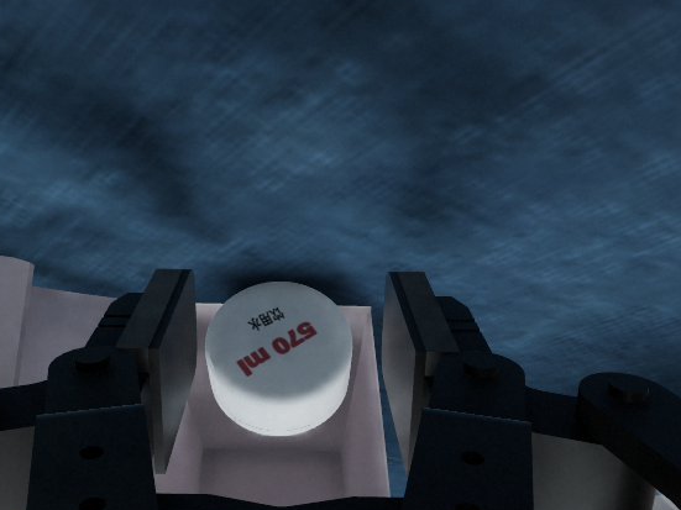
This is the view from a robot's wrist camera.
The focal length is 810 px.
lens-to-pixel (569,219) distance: 16.9 cm.
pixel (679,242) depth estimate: 17.8 cm.
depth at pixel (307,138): 14.4 cm.
